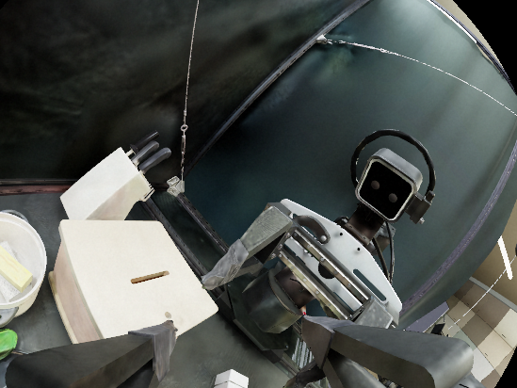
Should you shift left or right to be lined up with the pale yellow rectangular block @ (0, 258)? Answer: left
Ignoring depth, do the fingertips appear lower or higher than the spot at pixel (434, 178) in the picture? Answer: lower
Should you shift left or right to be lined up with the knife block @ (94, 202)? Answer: left
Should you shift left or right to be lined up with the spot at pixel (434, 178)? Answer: right
